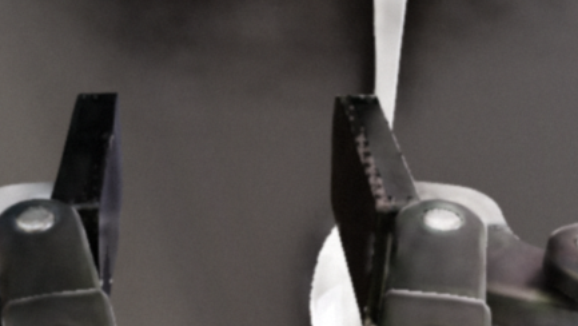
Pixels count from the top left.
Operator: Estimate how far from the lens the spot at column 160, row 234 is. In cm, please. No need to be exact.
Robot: 30 centimeters
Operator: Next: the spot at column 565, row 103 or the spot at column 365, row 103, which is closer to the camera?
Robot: the spot at column 365, row 103
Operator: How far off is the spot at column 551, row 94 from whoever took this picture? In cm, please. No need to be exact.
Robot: 29 centimeters
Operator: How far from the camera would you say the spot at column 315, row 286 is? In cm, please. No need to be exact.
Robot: 30 centimeters
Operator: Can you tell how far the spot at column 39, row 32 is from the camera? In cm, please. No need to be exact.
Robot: 28 centimeters
